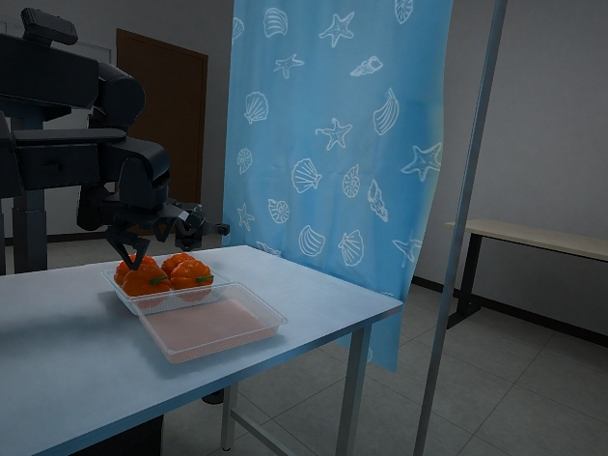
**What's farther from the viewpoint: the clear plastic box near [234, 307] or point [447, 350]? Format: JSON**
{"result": "point [447, 350]"}

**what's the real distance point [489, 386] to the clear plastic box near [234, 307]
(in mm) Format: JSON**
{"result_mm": 1768}

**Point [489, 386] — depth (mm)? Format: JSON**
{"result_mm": 1972}

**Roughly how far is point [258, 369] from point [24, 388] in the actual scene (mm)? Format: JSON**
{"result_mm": 309}

